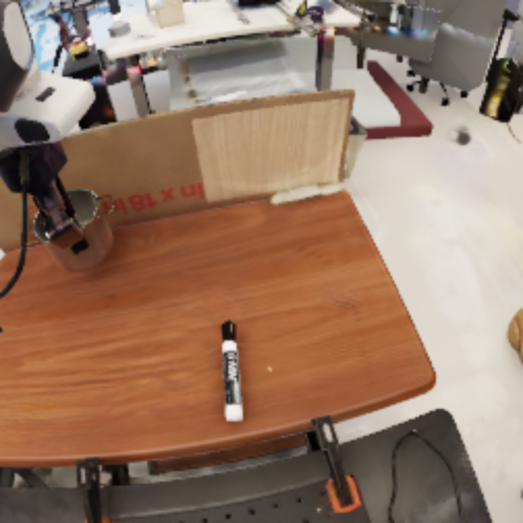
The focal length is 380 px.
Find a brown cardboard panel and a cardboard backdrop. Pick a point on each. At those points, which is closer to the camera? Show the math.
Brown cardboard panel: pixel (299, 152), depth ~ 54.8 cm
Cardboard backdrop: pixel (123, 160), depth ~ 48.6 cm
Compare the depths: 48.6 < 54.8
Closer to the camera: cardboard backdrop
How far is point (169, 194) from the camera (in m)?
0.550
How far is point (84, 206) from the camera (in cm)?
48.4
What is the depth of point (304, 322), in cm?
45.2
